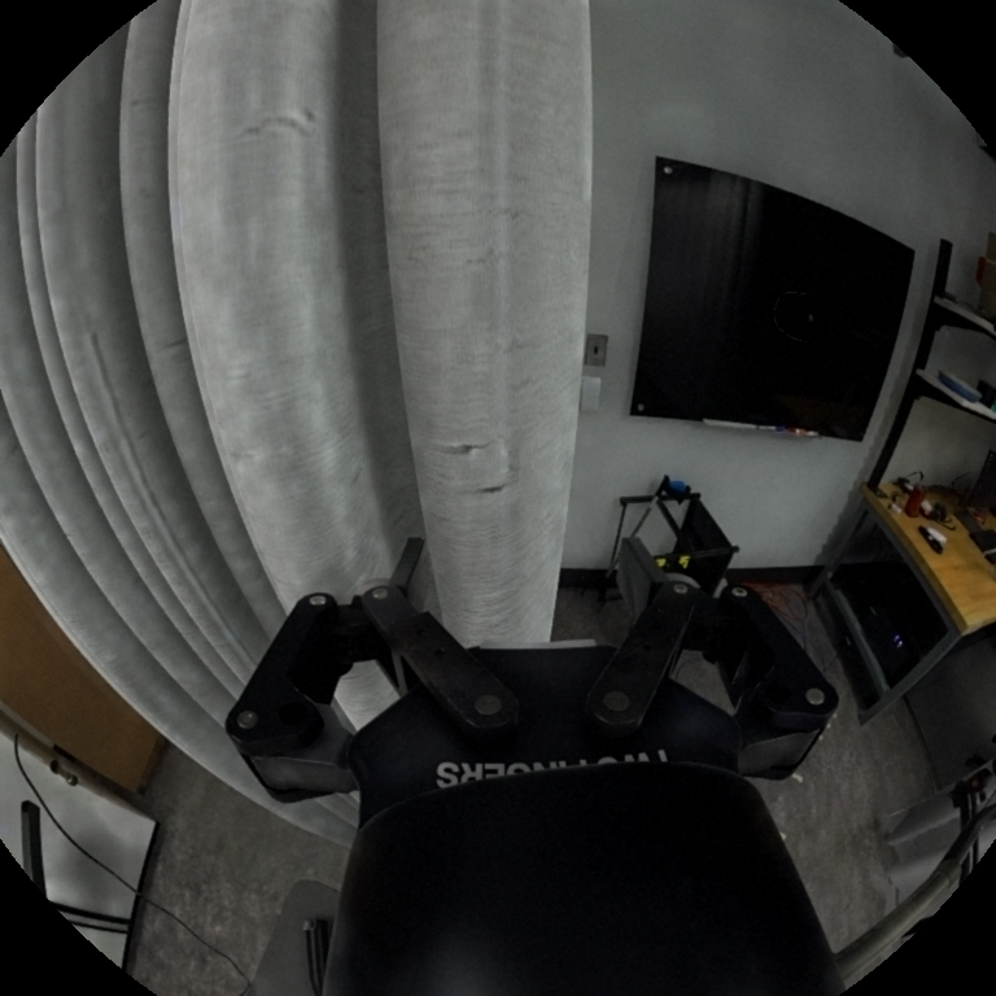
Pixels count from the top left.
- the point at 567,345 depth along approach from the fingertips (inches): 2.2
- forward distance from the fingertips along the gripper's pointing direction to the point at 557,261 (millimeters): 32
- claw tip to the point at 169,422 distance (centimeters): 24.9
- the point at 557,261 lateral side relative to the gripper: right
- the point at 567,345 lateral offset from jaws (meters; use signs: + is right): +0.024
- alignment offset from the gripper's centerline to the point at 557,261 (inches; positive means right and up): +0.6, +4.8
